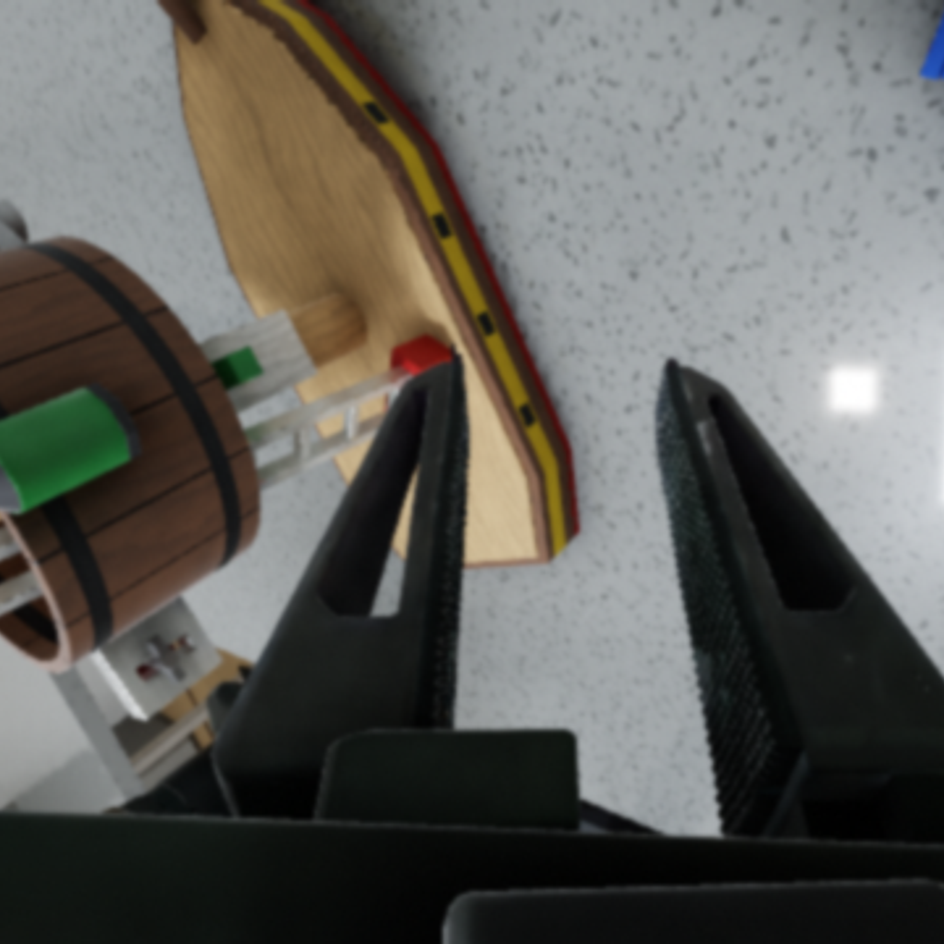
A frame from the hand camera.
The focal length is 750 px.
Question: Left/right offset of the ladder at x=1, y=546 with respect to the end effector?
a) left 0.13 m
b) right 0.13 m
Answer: a

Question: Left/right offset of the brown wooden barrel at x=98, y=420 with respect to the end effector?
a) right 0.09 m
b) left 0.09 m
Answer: b

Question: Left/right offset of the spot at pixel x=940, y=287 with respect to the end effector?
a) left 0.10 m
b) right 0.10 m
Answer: b

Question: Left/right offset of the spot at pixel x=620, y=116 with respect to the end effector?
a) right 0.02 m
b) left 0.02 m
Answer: a

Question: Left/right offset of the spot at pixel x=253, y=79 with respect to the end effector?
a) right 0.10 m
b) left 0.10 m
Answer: b

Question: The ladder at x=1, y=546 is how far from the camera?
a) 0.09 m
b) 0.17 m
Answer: b

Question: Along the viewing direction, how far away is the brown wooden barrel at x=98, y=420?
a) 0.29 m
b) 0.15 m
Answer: b

